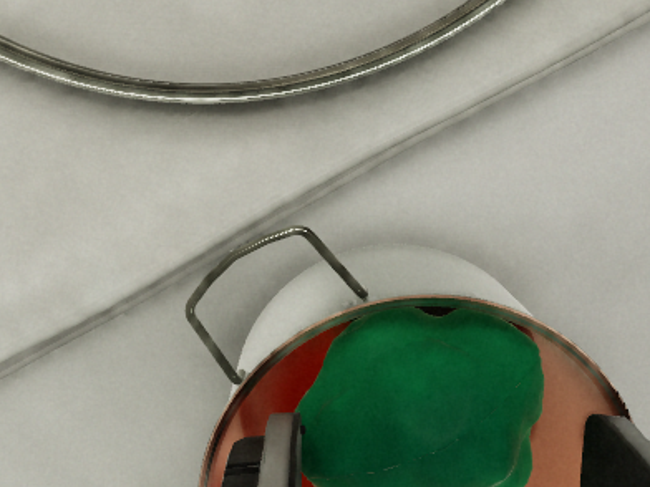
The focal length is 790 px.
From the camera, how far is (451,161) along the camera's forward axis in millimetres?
216

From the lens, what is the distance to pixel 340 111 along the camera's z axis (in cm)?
20.5

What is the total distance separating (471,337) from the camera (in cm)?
15.9

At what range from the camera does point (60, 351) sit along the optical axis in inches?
8.72

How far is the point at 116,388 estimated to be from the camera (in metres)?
0.224
